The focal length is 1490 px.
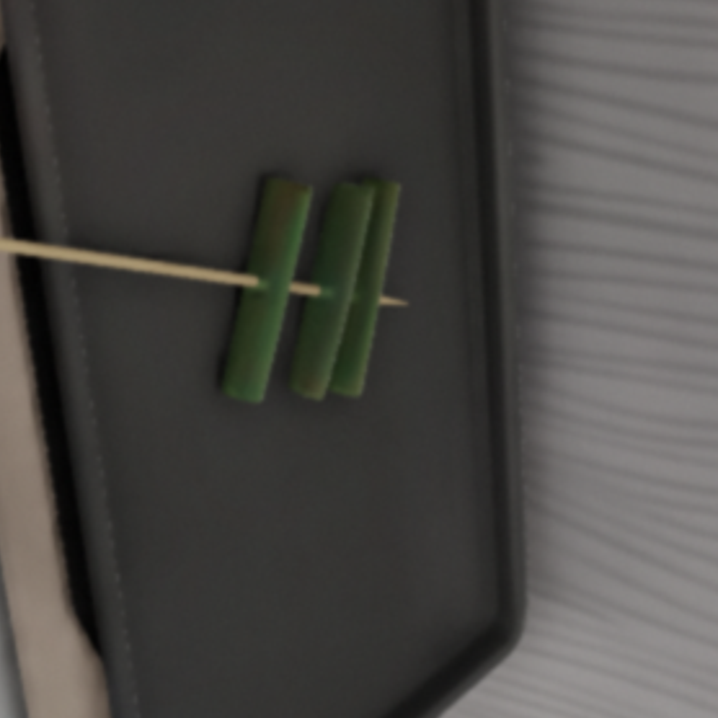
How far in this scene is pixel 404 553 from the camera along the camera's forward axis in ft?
1.658

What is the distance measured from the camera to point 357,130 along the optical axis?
0.437 metres

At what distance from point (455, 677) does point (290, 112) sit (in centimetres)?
22.3

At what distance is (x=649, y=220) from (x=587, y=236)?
0.96 inches

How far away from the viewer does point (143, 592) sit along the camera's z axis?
1.354 feet

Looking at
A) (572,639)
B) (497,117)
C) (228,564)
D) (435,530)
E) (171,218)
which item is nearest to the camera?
(171,218)

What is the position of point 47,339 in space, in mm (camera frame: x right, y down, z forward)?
(-78, -5, 371)

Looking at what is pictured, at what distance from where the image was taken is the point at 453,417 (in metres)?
0.509

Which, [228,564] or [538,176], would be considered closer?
[228,564]

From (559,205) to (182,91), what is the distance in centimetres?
16.7

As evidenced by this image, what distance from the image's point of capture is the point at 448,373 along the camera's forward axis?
50.1 centimetres

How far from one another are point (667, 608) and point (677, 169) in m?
0.158

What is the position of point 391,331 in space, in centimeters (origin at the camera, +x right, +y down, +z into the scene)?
(1.0, -0.9, 47.2)

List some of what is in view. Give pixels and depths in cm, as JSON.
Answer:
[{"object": "green bean skewer", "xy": [324, 334], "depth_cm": 43.1}]

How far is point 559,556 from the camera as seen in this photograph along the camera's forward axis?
0.556m

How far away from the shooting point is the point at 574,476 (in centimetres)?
53.9

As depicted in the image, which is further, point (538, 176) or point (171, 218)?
point (538, 176)

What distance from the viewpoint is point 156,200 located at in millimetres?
381
